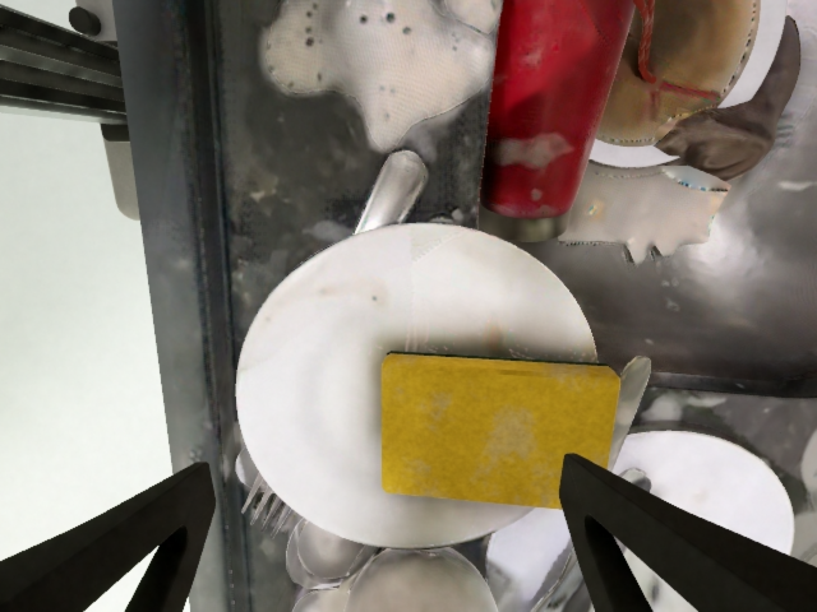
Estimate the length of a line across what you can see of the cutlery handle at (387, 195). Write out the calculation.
Real size ≈ 2.0 cm
Edges: (371, 187), (410, 207)
Size in pixels = √((410 − 371)² + (207 − 187)²) = 44 px
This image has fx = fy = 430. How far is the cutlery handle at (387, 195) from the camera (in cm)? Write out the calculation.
Depth = focal length × real size ÷ size in pixels = 430 × 2.0 ÷ 44 = 19.5 cm
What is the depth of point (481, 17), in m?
0.178
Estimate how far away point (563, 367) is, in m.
0.205
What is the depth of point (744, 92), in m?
0.321
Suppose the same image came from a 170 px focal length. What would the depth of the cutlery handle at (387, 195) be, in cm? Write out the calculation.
Depth = focal length × real size ÷ size in pixels = 170 × 2.0 ÷ 44 = 7.7 cm
